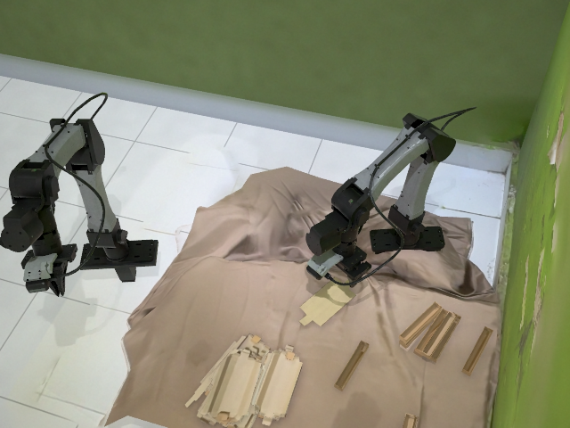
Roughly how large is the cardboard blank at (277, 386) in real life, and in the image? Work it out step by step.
Actual span ≈ 16.9 cm
Edges: (266, 417), (291, 351)
Span in pixels = √((291 - 266)² + (417 - 351)²) = 71 px
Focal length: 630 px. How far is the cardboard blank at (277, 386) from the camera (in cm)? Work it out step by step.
Depth = focal length × actual span / span in pixels = 630 × 16.9 / 71 = 150.0 cm
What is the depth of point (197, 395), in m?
1.504
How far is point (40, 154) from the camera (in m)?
1.293
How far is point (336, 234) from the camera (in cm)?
141.2
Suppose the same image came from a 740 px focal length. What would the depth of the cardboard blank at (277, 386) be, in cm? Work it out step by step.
Depth = focal length × actual span / span in pixels = 740 × 16.9 / 71 = 176.1 cm
